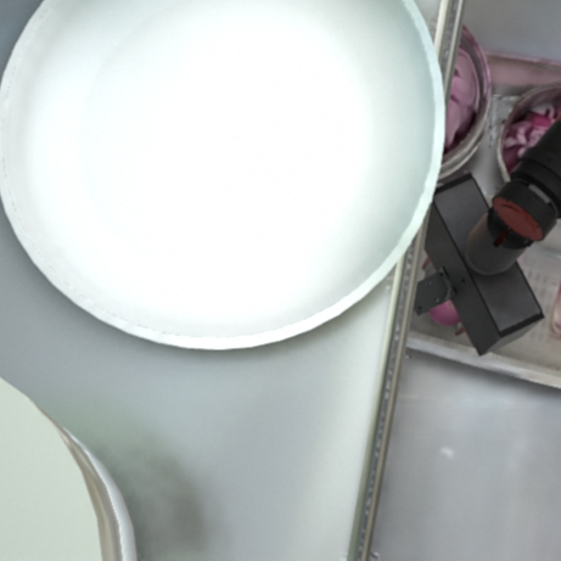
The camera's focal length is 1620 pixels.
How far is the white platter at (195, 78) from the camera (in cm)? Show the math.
Physical size ≈ 22.6 cm
Opposite edges: (5, 210), (435, 48)
Apparent size = sqrt((435 - 5)^2 + (210 - 48)^2) = 460 px
Depth = focal length * physical size / apparent size = 1620 * 22.6 / 460 = 79.6 cm
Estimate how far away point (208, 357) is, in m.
0.80
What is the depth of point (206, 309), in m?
0.79
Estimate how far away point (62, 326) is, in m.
0.81
